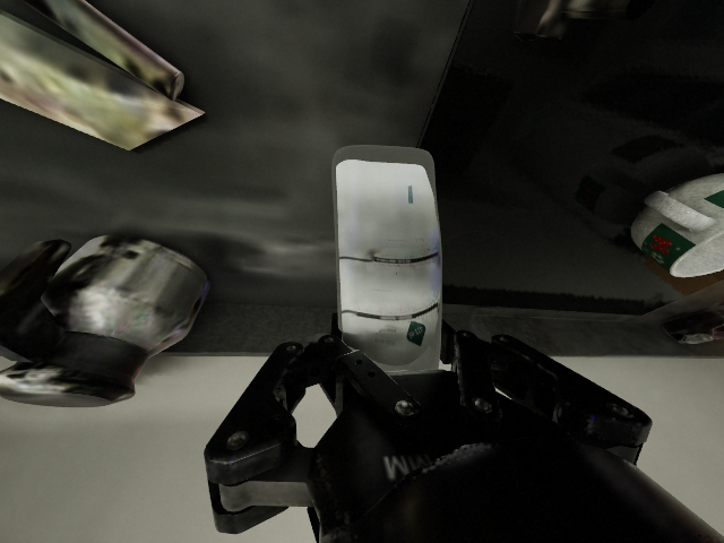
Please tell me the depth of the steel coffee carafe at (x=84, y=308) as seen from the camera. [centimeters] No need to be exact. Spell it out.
twenty-five centimetres
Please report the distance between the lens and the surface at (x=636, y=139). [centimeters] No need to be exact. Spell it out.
twenty-five centimetres
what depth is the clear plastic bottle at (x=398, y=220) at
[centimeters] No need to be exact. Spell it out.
thirteen centimetres
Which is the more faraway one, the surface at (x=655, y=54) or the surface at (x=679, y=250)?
the surface at (x=679, y=250)
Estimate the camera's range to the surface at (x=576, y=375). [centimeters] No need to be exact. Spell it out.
nine centimetres
